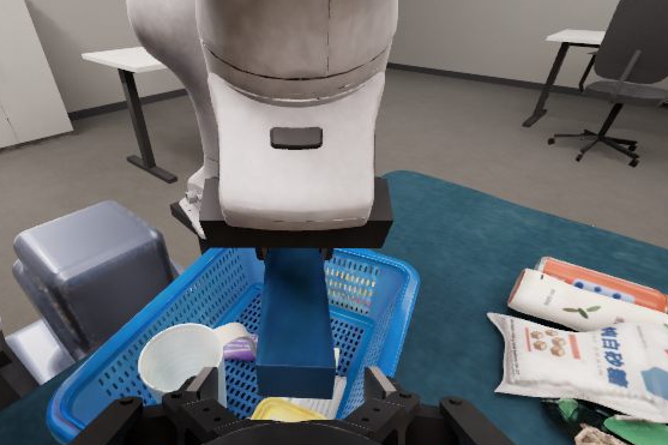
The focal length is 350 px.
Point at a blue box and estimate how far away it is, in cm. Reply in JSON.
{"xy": [299, 307], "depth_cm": 27.0}
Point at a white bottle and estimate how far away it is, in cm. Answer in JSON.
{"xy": [540, 293], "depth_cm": 48.0}
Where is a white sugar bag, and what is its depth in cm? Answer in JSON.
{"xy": [612, 368], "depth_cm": 39.6}
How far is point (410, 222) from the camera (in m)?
0.721
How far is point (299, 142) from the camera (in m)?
0.142
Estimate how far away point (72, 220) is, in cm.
67.3
